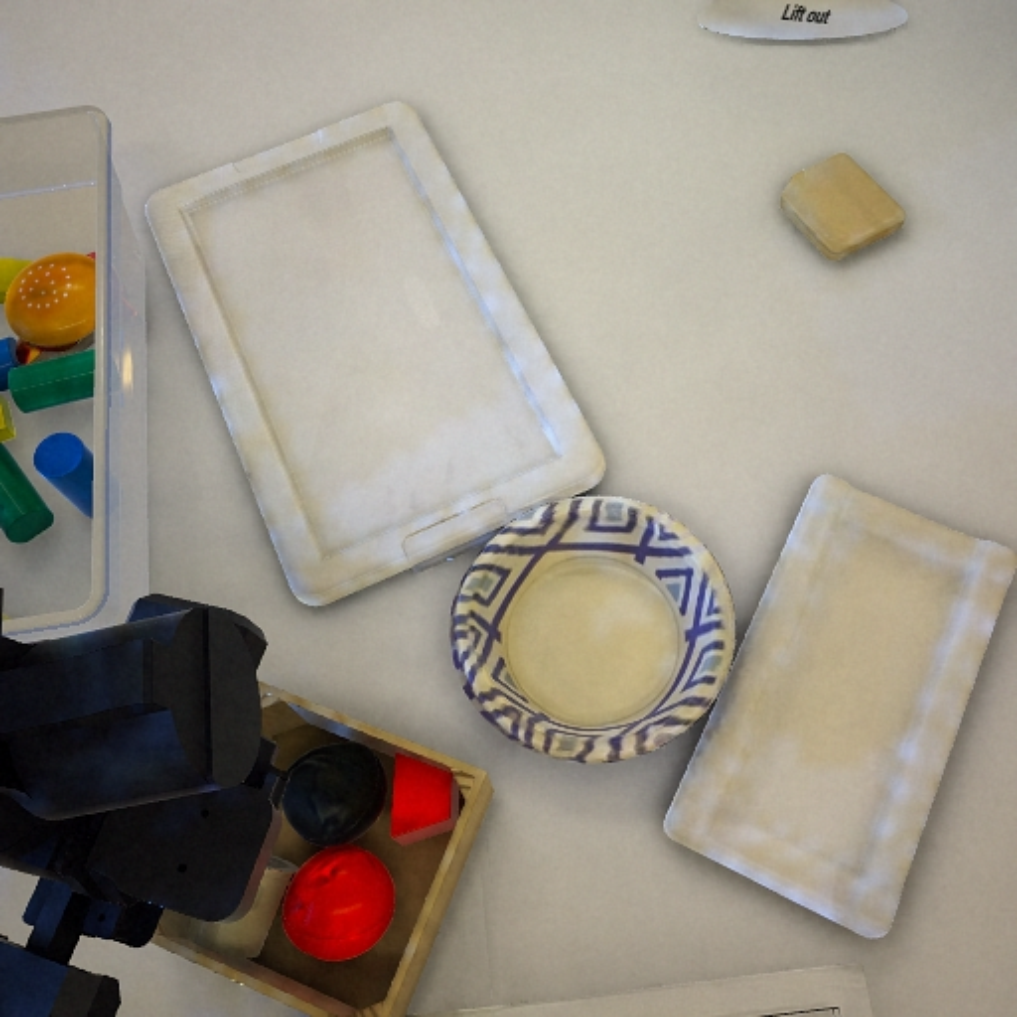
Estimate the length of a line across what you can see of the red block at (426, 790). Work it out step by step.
Actual size ≈ 4.0 cm
Opposite edges: (423, 838), (428, 764)
Size in pixels = √((428 - 423)² + (838 - 764)²) = 74 px
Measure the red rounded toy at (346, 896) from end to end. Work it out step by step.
Actual size ≈ 5.7 cm
Opposite edges: (296, 947), (381, 862)
Size in pixels = √((381 - 296)² + (947 - 862)²) = 120 px
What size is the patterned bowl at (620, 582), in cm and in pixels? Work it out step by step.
Actual size ≈ 15.2 cm
Opposite edges: (495, 728), (692, 532)
Size in pixels = √((692 - 495)² + (728 - 532)²) = 278 px
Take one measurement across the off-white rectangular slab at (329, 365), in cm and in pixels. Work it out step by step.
Actual size ≈ 20.4 cm
Opposite edges: (220, 408), (516, 293)
Size in pixels = √((516 - 220)² + (408 - 293)²) = 318 px
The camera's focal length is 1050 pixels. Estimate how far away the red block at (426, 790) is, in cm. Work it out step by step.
Distance = focal length × actual size / size in pixels = 1050 × 4.0 / 74 = 56.8 cm
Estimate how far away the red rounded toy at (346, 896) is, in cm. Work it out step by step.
Distance = focal length × actual size / size in pixels = 1050 × 5.7 / 120 = 49.9 cm
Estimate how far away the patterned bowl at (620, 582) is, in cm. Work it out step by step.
Distance = focal length × actual size / size in pixels = 1050 × 15.2 / 278 = 57.4 cm
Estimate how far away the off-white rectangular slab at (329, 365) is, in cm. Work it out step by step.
Distance = focal length × actual size / size in pixels = 1050 × 20.4 / 318 = 67.4 cm
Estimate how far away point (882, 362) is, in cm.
67.0
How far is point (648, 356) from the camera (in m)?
0.680
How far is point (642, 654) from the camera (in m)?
0.601
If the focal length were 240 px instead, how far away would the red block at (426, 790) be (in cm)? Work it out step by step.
Distance = focal length × actual size / size in pixels = 240 × 4.0 / 74 = 13.0 cm
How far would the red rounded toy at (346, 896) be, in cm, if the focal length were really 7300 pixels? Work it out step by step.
Distance = focal length × actual size / size in pixels = 7300 × 5.7 / 120 = 346.8 cm
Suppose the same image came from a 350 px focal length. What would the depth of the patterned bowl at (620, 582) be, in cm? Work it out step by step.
Distance = focal length × actual size / size in pixels = 350 × 15.2 / 278 = 19.1 cm
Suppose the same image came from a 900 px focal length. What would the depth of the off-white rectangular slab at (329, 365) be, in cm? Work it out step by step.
Distance = focal length × actual size / size in pixels = 900 × 20.4 / 318 = 57.7 cm
